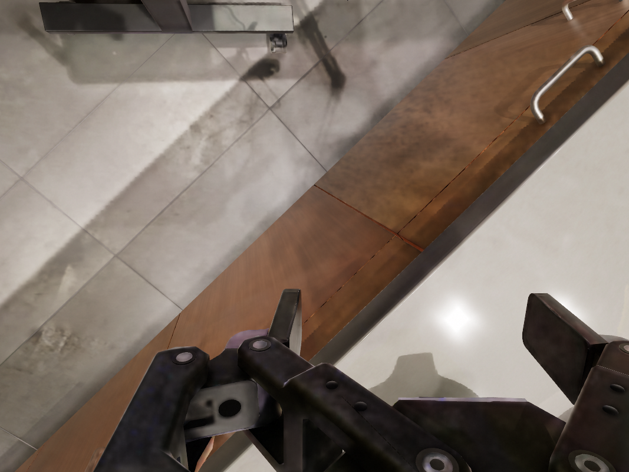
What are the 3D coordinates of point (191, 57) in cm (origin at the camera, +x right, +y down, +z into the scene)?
(-32.8, -47.8, 112.8)

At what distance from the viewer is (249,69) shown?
115.7 centimetres

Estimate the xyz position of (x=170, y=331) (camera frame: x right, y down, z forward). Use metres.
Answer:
(-0.367, 0.245, 1.079)

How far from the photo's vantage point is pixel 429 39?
3.998ft

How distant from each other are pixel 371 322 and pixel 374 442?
313 mm

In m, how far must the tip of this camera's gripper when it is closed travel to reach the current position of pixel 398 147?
0.692

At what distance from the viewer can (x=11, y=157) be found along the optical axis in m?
1.113

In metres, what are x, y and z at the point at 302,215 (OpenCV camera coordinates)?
(-0.028, -0.050, 0.982)

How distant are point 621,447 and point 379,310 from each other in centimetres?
31.6

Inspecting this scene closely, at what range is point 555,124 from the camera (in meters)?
0.396

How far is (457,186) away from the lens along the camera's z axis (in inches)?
19.85

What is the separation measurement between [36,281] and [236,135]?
2.239 ft

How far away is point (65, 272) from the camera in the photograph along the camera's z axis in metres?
1.196

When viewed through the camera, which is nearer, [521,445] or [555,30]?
[521,445]

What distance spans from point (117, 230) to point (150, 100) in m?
0.371

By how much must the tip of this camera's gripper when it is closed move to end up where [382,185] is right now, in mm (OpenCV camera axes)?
(82, -114, 545)

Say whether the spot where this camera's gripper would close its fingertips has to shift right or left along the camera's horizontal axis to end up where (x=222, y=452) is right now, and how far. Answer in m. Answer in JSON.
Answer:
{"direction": "left", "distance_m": 0.126}

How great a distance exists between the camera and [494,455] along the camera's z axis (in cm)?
7.7

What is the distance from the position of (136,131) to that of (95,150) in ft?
0.386

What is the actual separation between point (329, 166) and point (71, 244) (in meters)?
0.757

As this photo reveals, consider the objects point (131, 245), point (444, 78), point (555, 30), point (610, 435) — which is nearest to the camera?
point (610, 435)

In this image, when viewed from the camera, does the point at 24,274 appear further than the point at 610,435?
Yes

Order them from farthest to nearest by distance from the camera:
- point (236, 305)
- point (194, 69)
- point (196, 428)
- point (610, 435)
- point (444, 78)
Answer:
point (194, 69) → point (444, 78) → point (236, 305) → point (196, 428) → point (610, 435)

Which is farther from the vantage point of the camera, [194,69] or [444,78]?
[194,69]

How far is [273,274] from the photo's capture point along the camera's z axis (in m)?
0.793

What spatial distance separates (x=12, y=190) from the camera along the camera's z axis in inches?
44.48

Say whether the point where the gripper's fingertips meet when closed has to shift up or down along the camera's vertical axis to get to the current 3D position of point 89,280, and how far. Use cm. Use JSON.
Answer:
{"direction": "down", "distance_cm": 10.1}
